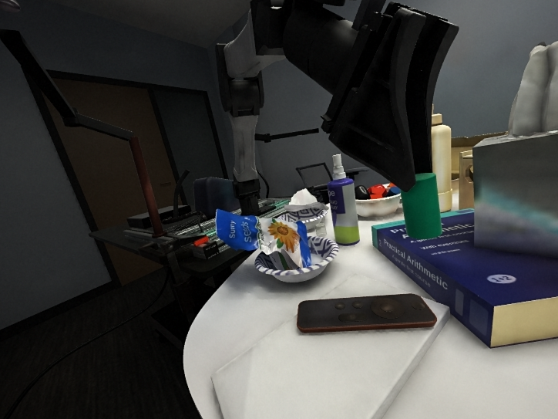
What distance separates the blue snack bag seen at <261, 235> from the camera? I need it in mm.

around 360 millimetres

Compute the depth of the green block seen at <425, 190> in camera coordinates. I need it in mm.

around 175 millimetres

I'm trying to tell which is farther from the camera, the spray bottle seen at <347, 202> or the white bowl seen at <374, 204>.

the white bowl

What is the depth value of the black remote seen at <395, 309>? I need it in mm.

around 219 millimetres

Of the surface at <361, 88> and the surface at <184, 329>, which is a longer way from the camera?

the surface at <184, 329>

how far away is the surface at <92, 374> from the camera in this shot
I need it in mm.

around 1212 millimetres

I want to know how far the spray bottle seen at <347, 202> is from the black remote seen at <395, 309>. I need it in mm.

around 225 millimetres

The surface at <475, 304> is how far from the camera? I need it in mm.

around 189 millimetres

